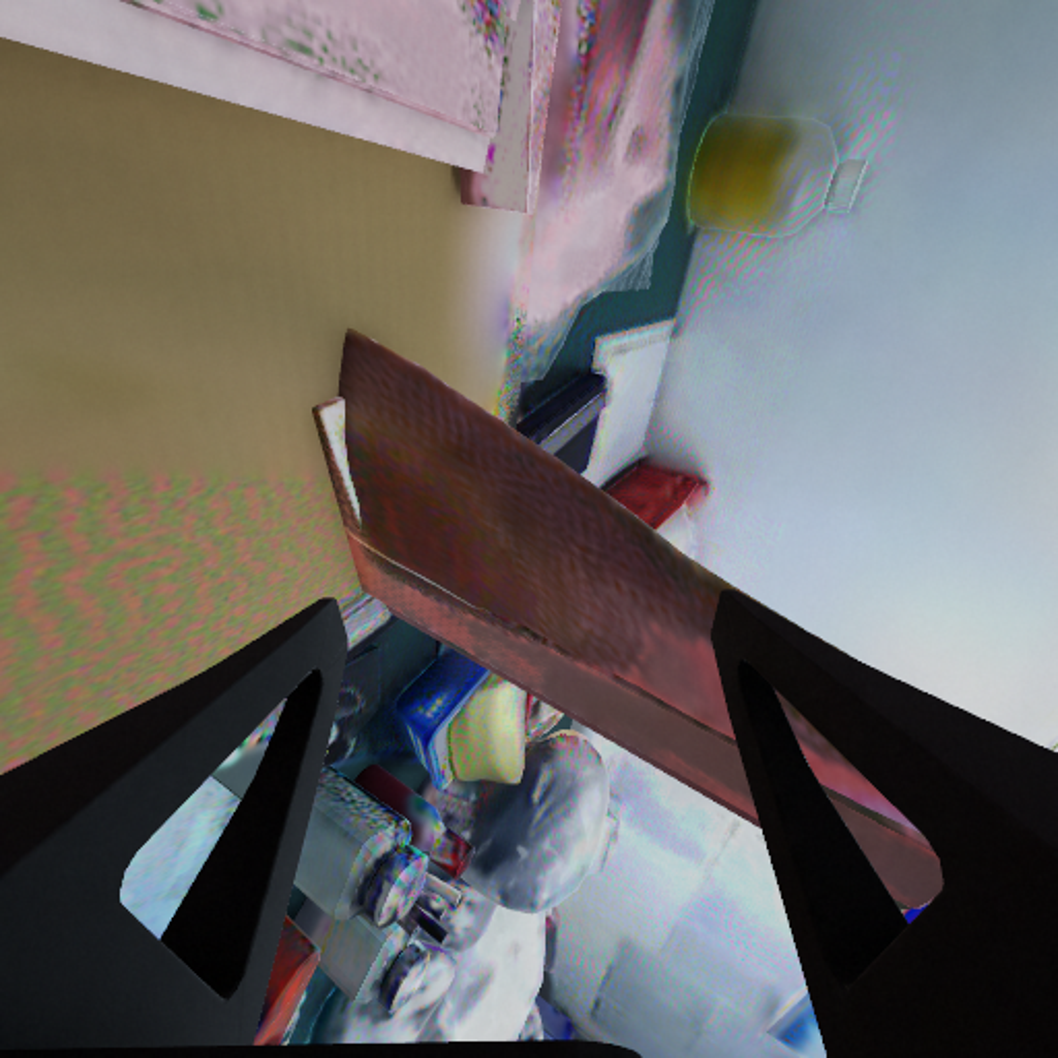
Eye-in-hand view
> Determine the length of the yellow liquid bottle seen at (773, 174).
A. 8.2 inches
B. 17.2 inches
A
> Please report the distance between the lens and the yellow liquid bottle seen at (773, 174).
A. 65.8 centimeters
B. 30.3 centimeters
A
